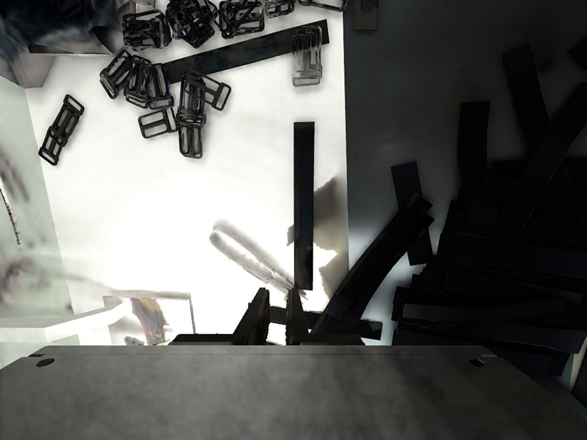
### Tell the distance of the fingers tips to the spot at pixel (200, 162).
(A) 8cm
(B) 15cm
(B) 15cm

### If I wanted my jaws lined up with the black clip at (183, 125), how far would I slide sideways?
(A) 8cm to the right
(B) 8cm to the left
(B) 8cm to the left

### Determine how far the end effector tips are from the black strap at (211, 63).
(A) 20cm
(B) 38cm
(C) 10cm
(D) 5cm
(A) 20cm

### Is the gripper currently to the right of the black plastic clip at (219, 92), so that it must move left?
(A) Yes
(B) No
(A) Yes

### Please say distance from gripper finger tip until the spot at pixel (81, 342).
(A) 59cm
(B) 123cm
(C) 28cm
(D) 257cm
(C) 28cm

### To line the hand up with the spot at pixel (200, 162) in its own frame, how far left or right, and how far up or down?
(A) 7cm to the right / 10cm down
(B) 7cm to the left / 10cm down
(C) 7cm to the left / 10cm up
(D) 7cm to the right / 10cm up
(C) 7cm to the left / 10cm up

